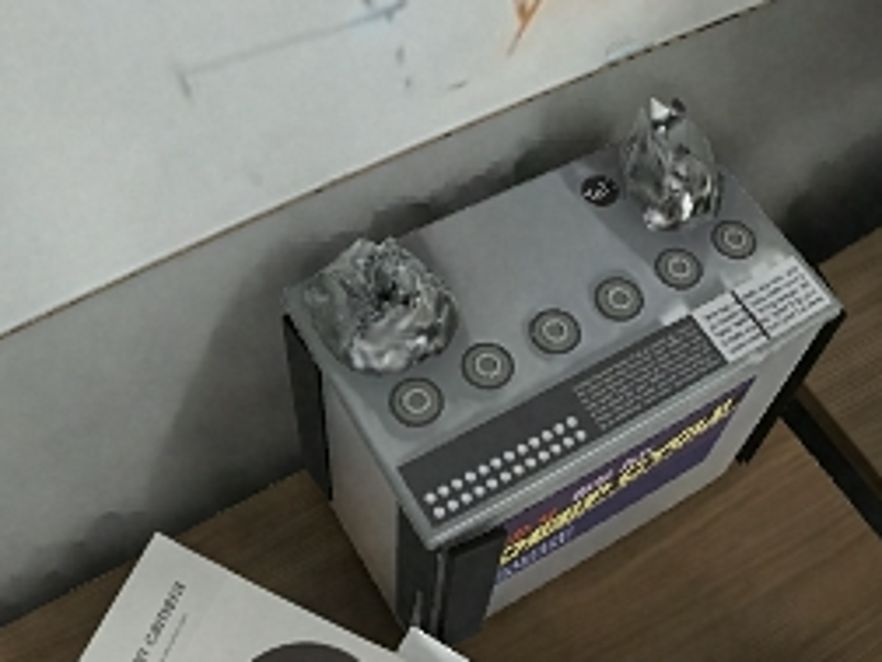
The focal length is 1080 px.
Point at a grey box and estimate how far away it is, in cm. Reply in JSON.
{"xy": [600, 369], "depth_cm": 47.1}
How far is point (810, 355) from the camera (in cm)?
54.6
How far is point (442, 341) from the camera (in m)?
0.467
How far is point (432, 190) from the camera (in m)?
0.546
